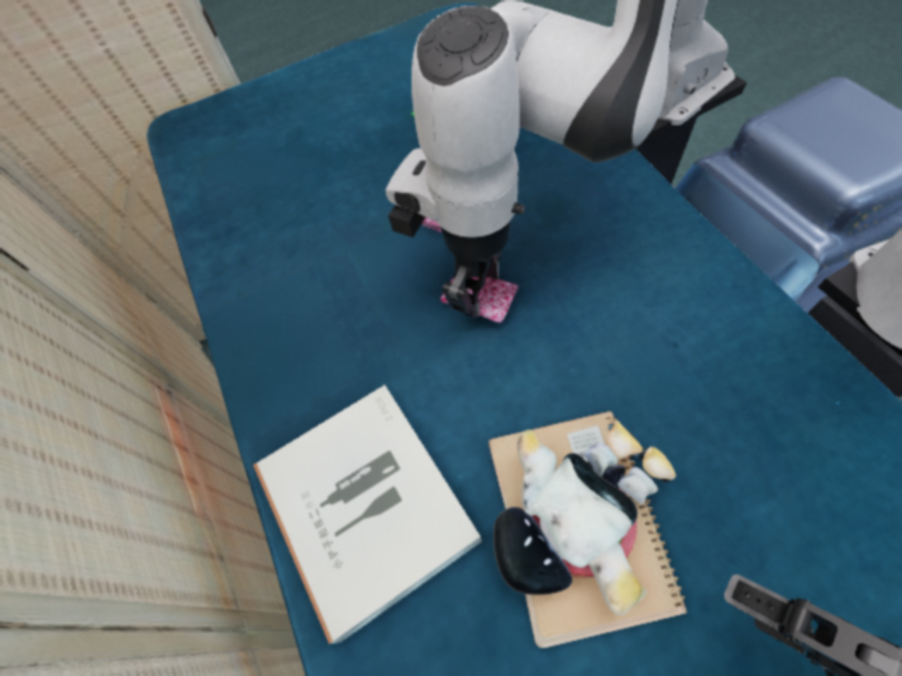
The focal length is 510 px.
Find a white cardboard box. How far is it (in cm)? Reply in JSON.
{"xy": [344, 516], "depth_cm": 53.6}
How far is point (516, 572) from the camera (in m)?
0.463
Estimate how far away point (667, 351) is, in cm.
63.5
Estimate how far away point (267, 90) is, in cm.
96.5
